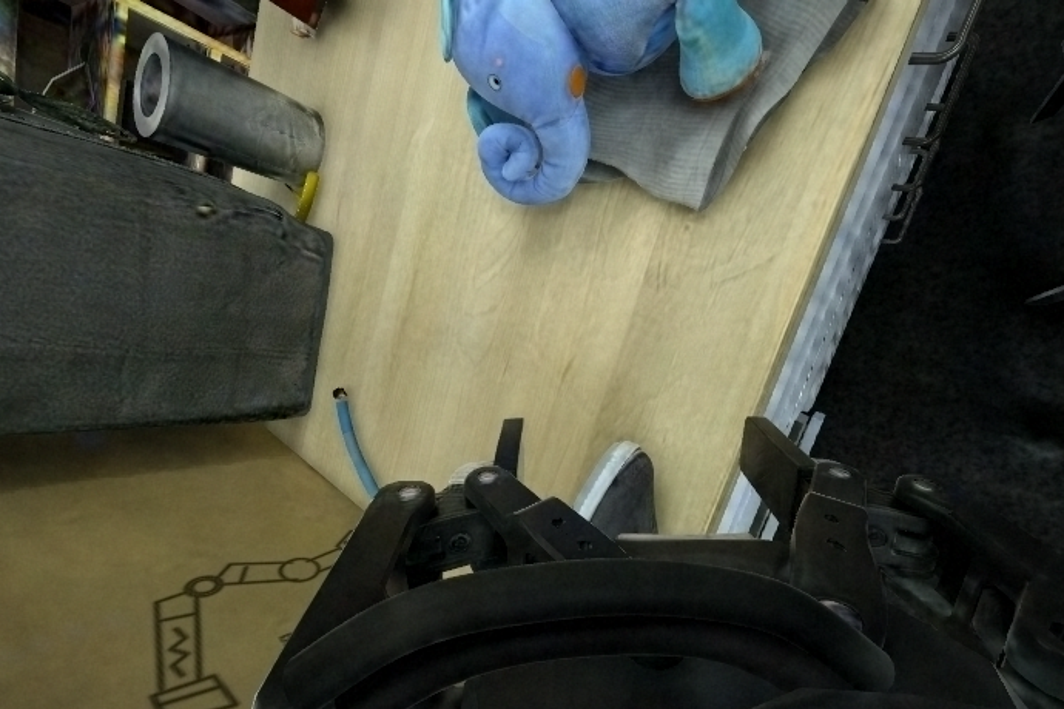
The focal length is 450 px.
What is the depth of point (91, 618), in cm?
30.5
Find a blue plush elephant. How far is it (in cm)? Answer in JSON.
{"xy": [514, 50], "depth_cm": 26.1}
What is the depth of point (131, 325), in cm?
41.7
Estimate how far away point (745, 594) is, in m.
0.042
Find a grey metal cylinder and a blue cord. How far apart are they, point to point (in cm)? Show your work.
Grey metal cylinder: at (250, 137), depth: about 50.3 cm
Blue cord: at (352, 440), depth: about 51.9 cm
Gap across the image: about 35.5 cm
Depth gap = 51.9 - 50.3 = 1.6 cm
Distance = sqrt(gap across the image^2 + depth gap^2) = sqrt(35.5^2 + 1.6^2) = 35.5 cm
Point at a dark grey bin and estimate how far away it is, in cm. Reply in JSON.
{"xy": [218, 276], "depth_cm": 46.4}
